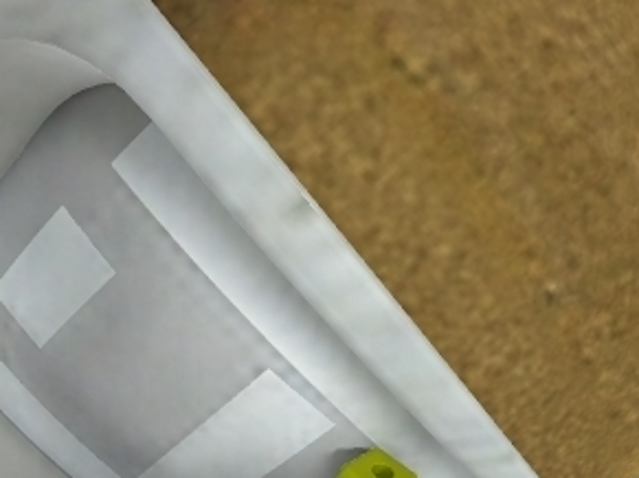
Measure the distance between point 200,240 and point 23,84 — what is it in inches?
4.17

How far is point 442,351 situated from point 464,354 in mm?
13

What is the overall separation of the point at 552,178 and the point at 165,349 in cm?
21.3

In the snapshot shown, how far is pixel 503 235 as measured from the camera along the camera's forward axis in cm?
20.9

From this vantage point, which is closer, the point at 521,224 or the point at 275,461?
the point at 521,224

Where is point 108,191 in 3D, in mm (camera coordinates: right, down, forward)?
(-100, -23, 198)

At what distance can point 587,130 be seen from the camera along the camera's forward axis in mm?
194

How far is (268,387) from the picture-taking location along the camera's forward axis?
0.224 metres

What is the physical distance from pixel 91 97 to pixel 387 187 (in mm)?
145

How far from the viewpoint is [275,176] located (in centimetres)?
9.9

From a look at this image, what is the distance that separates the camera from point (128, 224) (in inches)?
7.97

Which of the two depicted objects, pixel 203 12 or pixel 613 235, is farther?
pixel 613 235

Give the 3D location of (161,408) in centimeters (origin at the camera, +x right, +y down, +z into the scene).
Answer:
(-9.0, 9.3, 22.9)

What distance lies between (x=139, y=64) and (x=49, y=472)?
0.915ft

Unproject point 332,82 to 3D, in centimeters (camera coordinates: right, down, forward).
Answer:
(0.5, -6.9, 19.2)

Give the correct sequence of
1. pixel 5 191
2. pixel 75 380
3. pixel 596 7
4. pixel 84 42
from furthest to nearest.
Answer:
pixel 75 380, pixel 5 191, pixel 596 7, pixel 84 42

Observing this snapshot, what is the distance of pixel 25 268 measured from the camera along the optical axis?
0.683 feet

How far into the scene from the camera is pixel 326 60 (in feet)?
0.620

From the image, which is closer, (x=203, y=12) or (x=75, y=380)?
(x=203, y=12)

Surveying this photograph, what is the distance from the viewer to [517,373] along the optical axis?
0.230m

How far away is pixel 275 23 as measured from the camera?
0.185m

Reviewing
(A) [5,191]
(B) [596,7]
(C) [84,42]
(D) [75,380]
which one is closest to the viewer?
(C) [84,42]

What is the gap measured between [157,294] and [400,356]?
0.142 m
